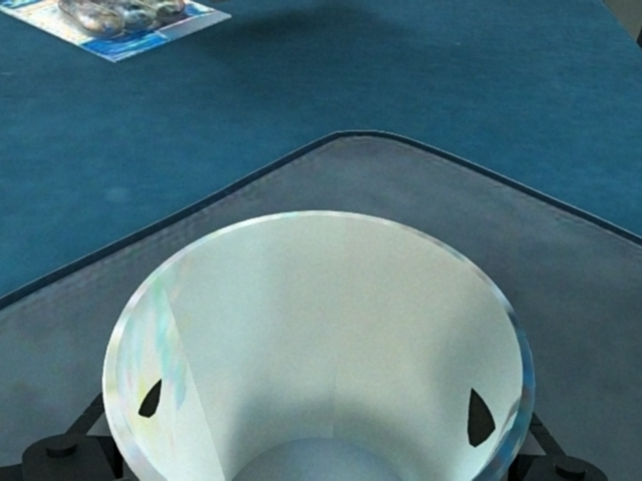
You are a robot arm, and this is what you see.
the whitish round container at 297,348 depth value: 6.8 inches
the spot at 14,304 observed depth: 10.7 inches
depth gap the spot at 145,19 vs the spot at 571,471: 15.9 inches
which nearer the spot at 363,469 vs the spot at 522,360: The spot at 522,360
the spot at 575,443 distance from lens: 9.0 inches
